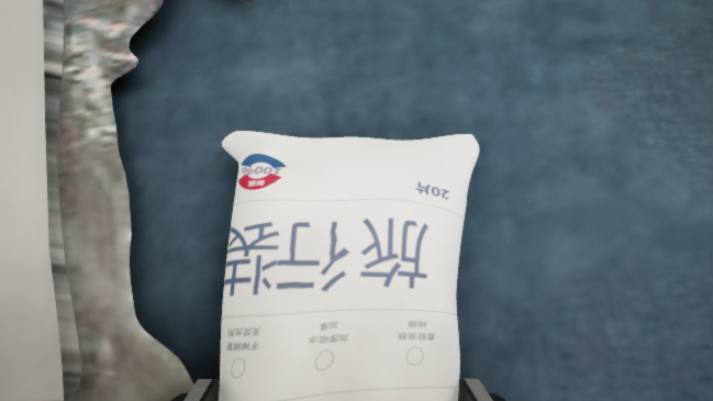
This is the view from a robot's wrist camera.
How long would a straight line from the spot at pixel 371,100 to the white packet near 385,304 be? 4.6 inches.
How long would a straight line from the spot at pixel 199,188 to the spot at pixel 180,164 be? 0.6 inches.
How long would a straight line from the spot at pixel 611,369 to the spot at pixel 47,366 be? 8.6 inches.
How long would a straight line from the spot at pixel 533,314 to the spot at pixel 171,25 be? 9.0 inches.
What's the range from the camera to the spot at pixel 533,314? 8.8 inches.
Depth of the white packet near 385,304 from the viewer? 7.0 inches.
From where the camera stands, is the spot at pixel 371,100 or the spot at pixel 47,366 closer? The spot at pixel 47,366.
Can you tell how far the spot at pixel 171,25 is from the camera? 10.6 inches.
